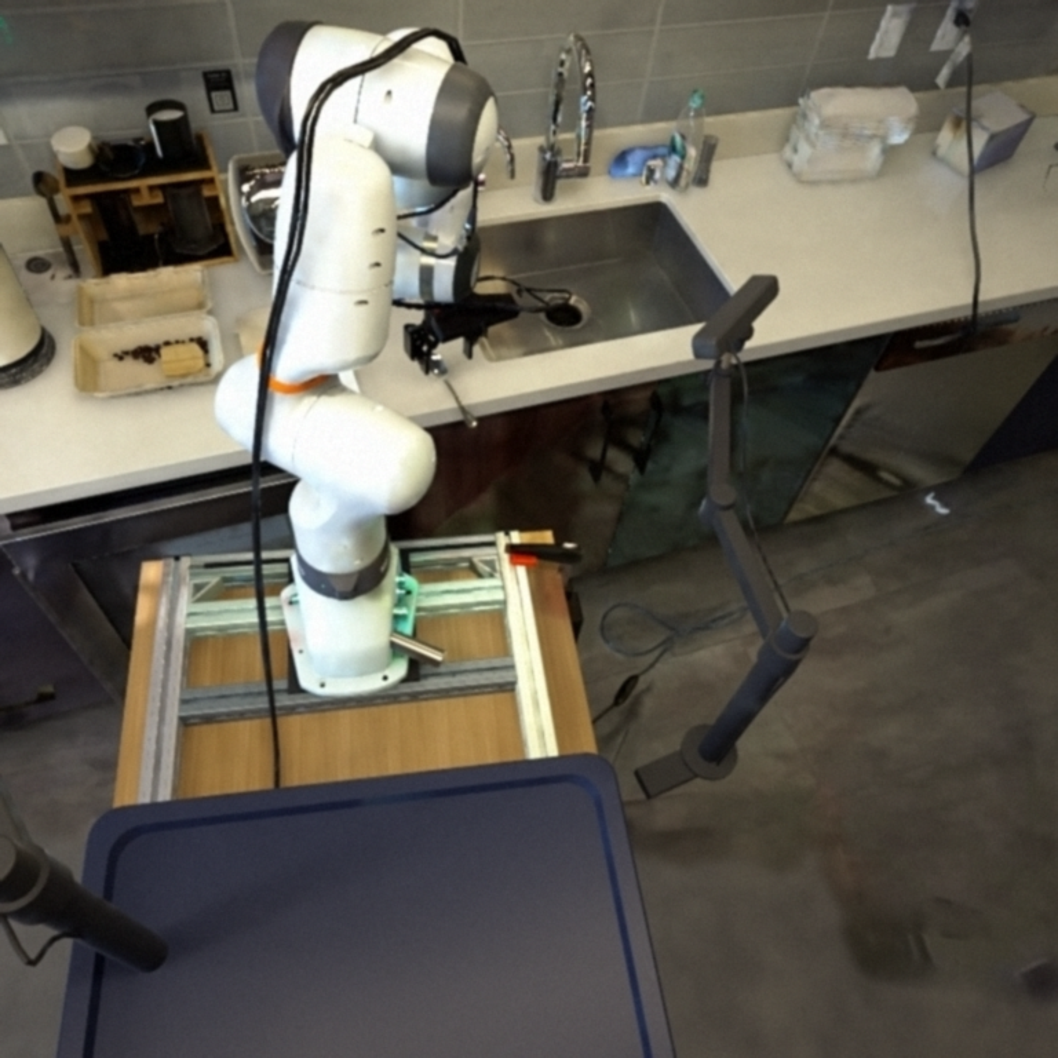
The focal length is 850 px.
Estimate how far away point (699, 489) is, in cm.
205.6
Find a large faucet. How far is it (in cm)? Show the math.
Position in the image: (544, 178)
Opposite edges: (534, 173), (580, 179)
Apparent size = √((580 - 534)² + (179 - 173)²) = 46 px
True size ≈ 10.1 cm
Distance = focal length · true size / apparent size = 850 · 10.1 / 46 = 186.6 cm
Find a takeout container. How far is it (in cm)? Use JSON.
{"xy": [185, 301], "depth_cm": 155.7}
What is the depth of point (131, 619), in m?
1.598
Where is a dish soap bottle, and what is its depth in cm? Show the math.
Position in the image: (686, 156)
Opposite edges: (674, 191), (699, 89)
Apparent size = √((699 - 674)² + (191 - 89)²) = 105 px
True size ≈ 21.3 cm
Distance = focal length · true size / apparent size = 850 · 21.3 / 105 = 172.4 cm
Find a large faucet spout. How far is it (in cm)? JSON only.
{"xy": [586, 141], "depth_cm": 151.5}
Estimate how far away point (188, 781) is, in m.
1.056
